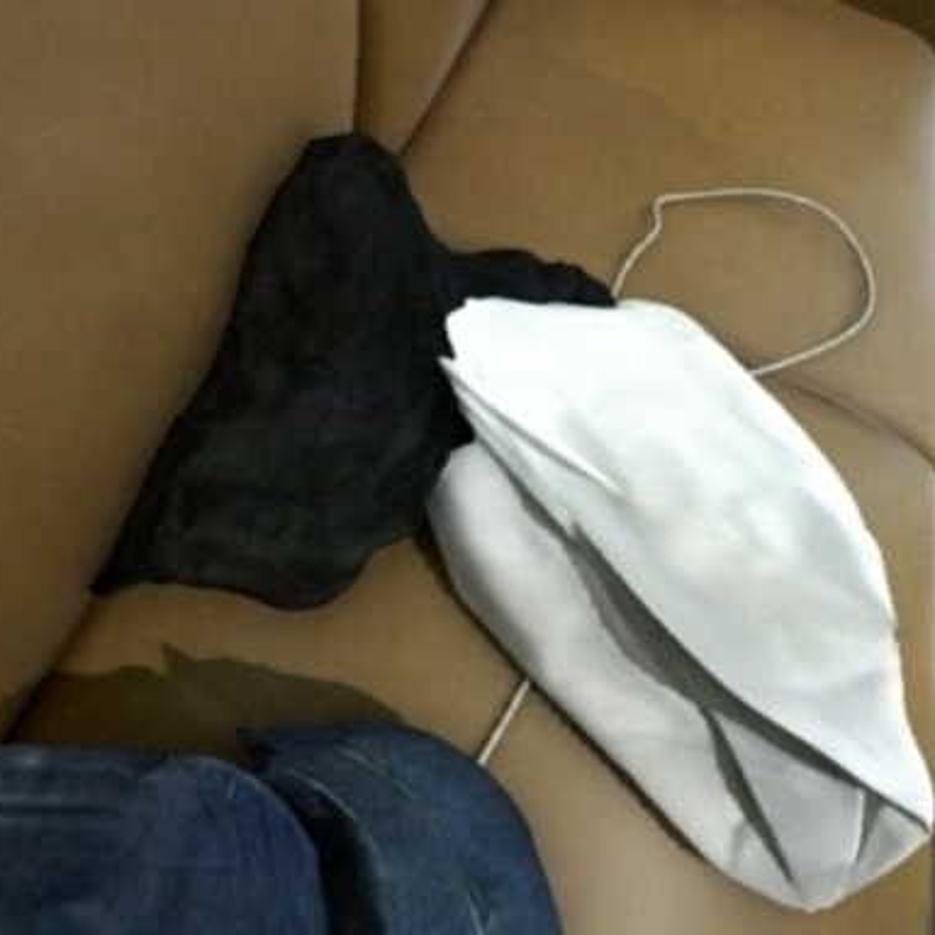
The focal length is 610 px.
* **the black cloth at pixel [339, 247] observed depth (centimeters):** 27.5
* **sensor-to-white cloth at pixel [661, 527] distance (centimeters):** 25.5
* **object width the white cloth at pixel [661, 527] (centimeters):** 18.7
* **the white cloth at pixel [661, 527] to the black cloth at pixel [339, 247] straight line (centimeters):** 18.7
